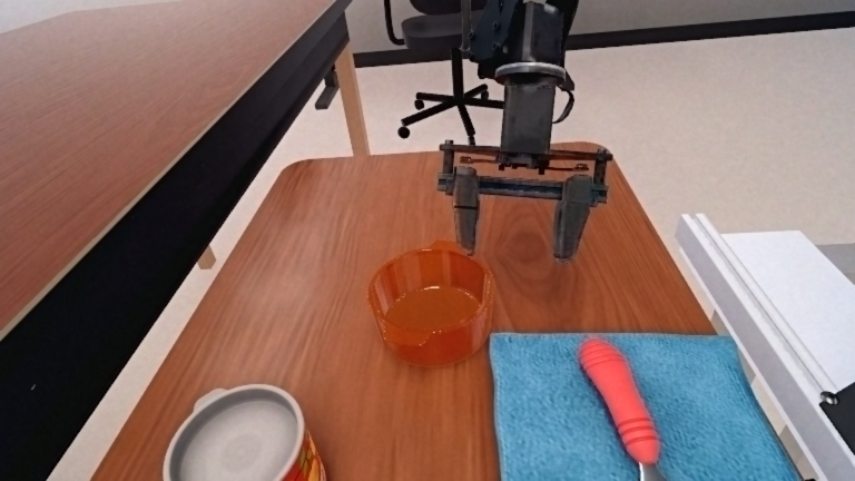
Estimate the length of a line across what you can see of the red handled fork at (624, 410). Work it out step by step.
Real size ~ 1.9 cm
Edges: (612, 417), (643, 402)
Apparent size = sqrt((643 - 612)**2 + (417 - 402)**2) = 34 px
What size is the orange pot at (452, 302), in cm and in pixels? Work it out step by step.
Real size ~ 8.3 cm
Edges: (376, 325), (494, 284)
Apparent size = sqrt((494 - 376)**2 + (325 - 284)**2) = 125 px
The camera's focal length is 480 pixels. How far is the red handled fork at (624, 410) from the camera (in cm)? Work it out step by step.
Distance from the camera = focal length * real size / apparent size = 480 * 1.9 / 34 = 26.8 cm
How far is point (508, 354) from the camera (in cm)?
30.5
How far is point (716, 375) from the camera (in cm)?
28.1
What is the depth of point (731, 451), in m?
0.244
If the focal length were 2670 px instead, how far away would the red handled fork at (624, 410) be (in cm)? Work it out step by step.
Distance from the camera = focal length * real size / apparent size = 2670 * 1.9 / 34 = 149.2 cm
